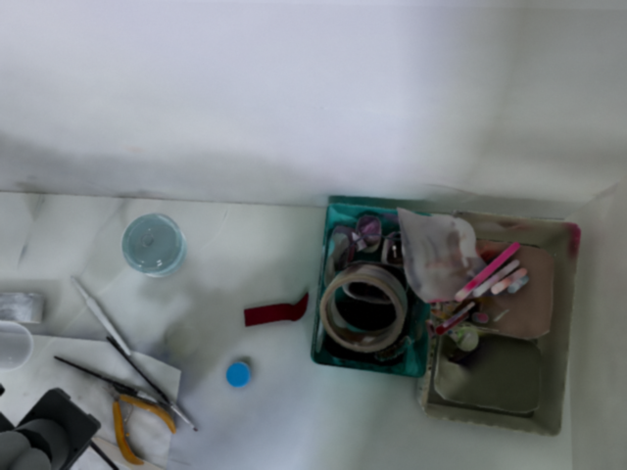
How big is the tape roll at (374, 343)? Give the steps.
Real span ~ 10.0 cm
Edges: (344, 347), (384, 269)
Span in pixels = sqrt((384 - 344)**2 + (347 - 269)**2) = 88 px
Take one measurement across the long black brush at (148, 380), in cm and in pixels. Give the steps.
Real span ~ 16.8 cm
Edges: (105, 337), (197, 430)
Span in pixels = sqrt((197 - 105)**2 + (430 - 337)**2) = 131 px
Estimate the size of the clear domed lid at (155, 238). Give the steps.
Real span ~ 7.8 cm
Edges: (129, 265), (174, 220)
Span in pixels = sqrt((174 - 129)**2 + (265 - 220)**2) = 64 px
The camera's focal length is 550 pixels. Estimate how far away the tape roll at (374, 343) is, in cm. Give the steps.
Depth = focal length * real span / span in pixels = 550 * 10.0 / 88 = 62.5 cm
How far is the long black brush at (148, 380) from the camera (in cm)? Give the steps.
Depth = focal length * real span / span in pixels = 550 * 16.8 / 131 = 70.5 cm
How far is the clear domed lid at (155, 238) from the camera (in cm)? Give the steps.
Depth = focal length * real span / span in pixels = 550 * 7.8 / 64 = 67.0 cm
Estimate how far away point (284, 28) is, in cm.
35.4
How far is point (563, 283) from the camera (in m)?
0.63
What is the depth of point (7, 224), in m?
0.76
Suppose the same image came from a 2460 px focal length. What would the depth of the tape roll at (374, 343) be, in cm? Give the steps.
Depth = focal length * real span / span in pixels = 2460 * 10.0 / 88 = 279.5 cm
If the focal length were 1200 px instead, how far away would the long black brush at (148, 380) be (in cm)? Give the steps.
Depth = focal length * real span / span in pixels = 1200 * 16.8 / 131 = 153.9 cm
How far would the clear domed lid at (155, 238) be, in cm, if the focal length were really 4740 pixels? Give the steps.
Depth = focal length * real span / span in pixels = 4740 * 7.8 / 64 = 577.7 cm
